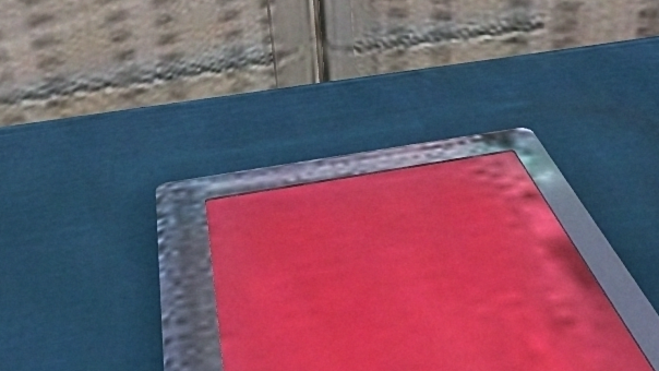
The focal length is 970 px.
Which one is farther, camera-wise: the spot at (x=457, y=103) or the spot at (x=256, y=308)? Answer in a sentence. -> In terms of distance to the camera, between the spot at (x=457, y=103) and the spot at (x=256, y=308) the larger belongs to the spot at (x=457, y=103).
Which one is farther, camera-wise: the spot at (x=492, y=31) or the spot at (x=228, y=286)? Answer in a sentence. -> In terms of distance to the camera, between the spot at (x=492, y=31) and the spot at (x=228, y=286) the larger belongs to the spot at (x=492, y=31).
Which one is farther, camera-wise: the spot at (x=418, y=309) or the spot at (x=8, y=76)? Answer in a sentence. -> In terms of distance to the camera, between the spot at (x=418, y=309) and the spot at (x=8, y=76) the larger belongs to the spot at (x=8, y=76).
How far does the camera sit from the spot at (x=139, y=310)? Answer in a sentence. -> The camera is separated from the spot at (x=139, y=310) by 21.0 cm.
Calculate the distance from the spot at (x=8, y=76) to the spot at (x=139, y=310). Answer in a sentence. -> The estimated distance from the spot at (x=139, y=310) to the spot at (x=8, y=76) is 28.2 cm.
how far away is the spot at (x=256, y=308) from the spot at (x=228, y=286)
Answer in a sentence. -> The segment joining the spot at (x=228, y=286) and the spot at (x=256, y=308) has a length of 0.9 cm.
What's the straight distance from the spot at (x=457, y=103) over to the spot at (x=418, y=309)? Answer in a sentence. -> The segment joining the spot at (x=457, y=103) and the spot at (x=418, y=309) has a length of 10.2 cm.
